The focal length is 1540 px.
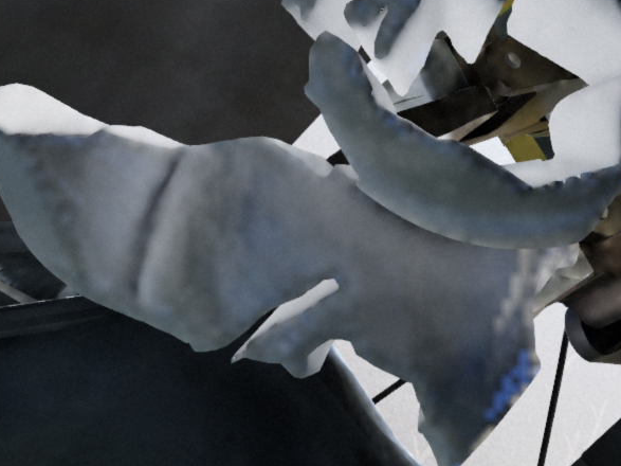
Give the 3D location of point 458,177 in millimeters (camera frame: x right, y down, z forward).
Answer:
(21, -8, 214)

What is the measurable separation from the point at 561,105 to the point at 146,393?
125 mm

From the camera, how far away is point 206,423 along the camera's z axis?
0.34 m

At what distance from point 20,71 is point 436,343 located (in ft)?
1.38

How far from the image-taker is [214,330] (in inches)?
10.23

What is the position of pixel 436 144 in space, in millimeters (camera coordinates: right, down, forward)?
(17, -12, 211)

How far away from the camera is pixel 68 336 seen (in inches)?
13.58

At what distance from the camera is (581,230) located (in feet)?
0.74

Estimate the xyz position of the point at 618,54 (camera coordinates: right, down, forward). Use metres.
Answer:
(0.046, -0.027, 0.227)

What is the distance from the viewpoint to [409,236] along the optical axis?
0.825ft

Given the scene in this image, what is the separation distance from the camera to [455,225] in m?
0.23

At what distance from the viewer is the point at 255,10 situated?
705 mm

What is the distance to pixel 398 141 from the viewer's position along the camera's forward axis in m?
0.21

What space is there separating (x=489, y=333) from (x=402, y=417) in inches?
78.44

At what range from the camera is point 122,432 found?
34.4cm

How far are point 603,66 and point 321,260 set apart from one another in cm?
5.5

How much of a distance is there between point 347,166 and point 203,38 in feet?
1.44
